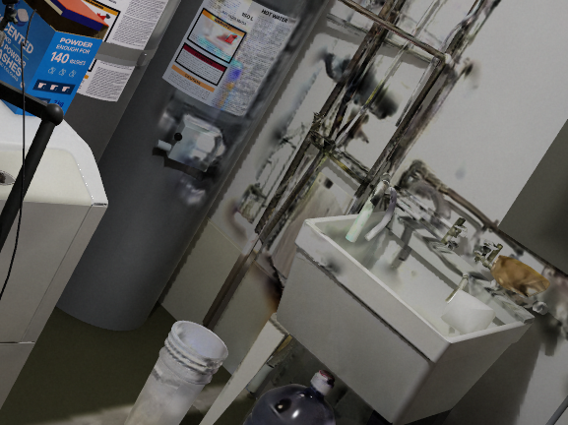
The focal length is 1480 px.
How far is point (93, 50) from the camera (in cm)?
375.1
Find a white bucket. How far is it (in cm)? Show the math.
Location: (187, 353)
Endpoints: (149, 374), (196, 398)
Size in pixels = √((196 - 149)² + (398 - 374)²) = 53 px
Actual size ≈ 15.8 cm
Distance from the camera = focal length · actual size / size in pixels = 1480 · 15.8 / 53 = 441.2 cm
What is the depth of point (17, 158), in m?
3.56
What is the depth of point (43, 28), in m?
3.66
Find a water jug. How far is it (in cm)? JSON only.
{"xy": [263, 413], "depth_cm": 432.4}
